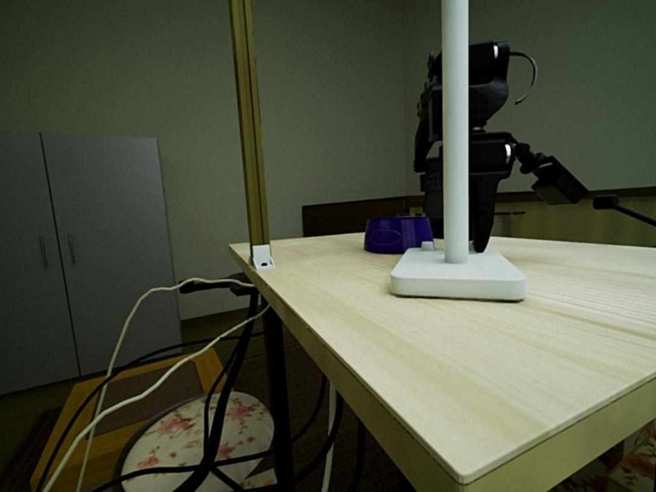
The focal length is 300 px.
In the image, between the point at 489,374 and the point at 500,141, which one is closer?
the point at 489,374

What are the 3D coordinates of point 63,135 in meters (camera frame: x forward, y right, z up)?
(1.390, -1.199, 0.500)

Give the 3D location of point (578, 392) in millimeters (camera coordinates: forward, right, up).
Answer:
(90, 77, -45)

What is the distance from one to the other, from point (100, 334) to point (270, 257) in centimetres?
164.3

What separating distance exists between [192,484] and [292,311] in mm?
137

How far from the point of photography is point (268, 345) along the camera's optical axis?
58.4cm

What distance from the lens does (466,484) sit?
6.6 centimetres

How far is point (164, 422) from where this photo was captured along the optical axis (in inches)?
21.45

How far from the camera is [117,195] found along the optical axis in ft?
4.91

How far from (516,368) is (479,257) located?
0.15 m

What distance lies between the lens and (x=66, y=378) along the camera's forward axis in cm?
146.8

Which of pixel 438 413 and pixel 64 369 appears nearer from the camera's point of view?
pixel 438 413

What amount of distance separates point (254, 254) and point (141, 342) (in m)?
1.63

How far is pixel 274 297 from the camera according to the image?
235 millimetres

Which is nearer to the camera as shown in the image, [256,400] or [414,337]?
[414,337]

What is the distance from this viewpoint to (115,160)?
4.863 feet

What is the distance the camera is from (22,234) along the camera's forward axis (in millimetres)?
1356
